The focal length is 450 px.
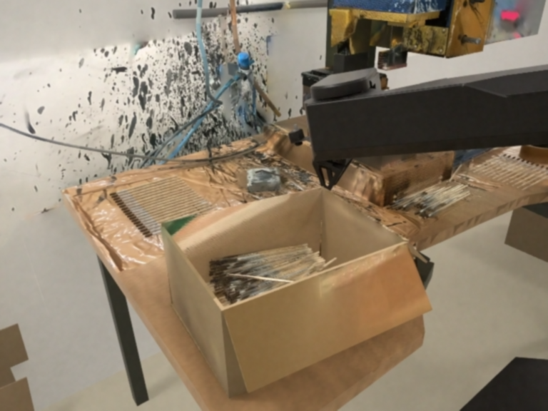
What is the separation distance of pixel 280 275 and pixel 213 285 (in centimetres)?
11.2

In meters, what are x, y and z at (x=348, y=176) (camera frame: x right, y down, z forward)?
(0.179, -0.069, 1.082)

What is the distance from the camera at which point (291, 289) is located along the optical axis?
551 mm

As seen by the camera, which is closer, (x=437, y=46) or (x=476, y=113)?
(x=476, y=113)

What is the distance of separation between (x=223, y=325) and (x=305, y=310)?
0.101 m

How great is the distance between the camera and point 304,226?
79.0 centimetres

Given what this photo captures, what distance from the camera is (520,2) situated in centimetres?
105.5

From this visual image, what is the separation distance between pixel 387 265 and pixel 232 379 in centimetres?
25.2

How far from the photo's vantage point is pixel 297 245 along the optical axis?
79.2 cm

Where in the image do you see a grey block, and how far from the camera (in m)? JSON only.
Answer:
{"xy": [257, 184], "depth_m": 1.090}

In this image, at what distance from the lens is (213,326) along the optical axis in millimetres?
561

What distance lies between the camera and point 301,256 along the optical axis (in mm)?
763

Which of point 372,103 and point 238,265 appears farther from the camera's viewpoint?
point 238,265

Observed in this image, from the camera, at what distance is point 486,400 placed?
1137 millimetres

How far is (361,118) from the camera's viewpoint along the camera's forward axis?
0.581m

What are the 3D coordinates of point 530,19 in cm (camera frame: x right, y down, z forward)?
(63.0, -45.6, 110.7)

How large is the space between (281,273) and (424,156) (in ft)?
1.842

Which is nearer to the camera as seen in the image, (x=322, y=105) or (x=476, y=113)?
(x=476, y=113)

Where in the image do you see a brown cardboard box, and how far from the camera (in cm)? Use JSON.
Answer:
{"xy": [374, 272], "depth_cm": 60.0}
